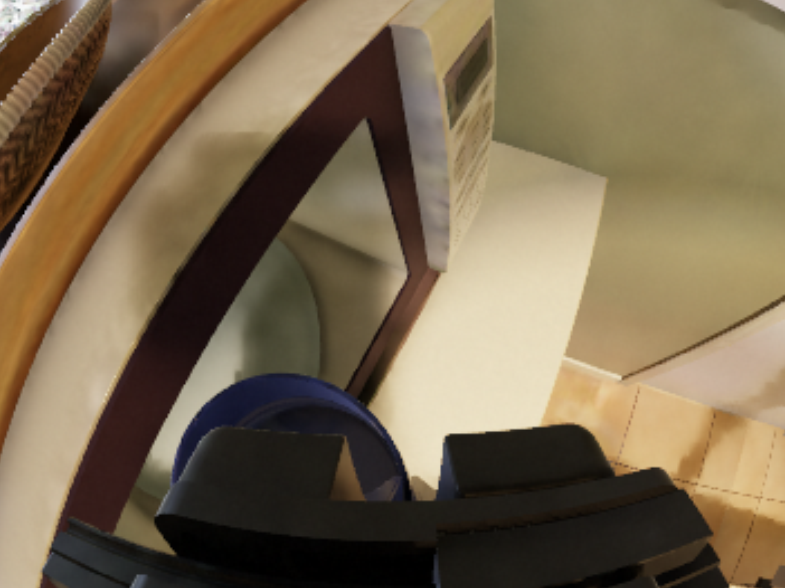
<question>sideways move needed to align with the brown woven bowl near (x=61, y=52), in mm? Use a full sentence.</question>
<answer>The lateral shift required before the jaws line up with the brown woven bowl is 138 mm to the left.</answer>
<question>8 mm forward along the gripper axis — would that still leave it short of the brown woven bowl? Yes or no?</question>
<answer>yes</answer>
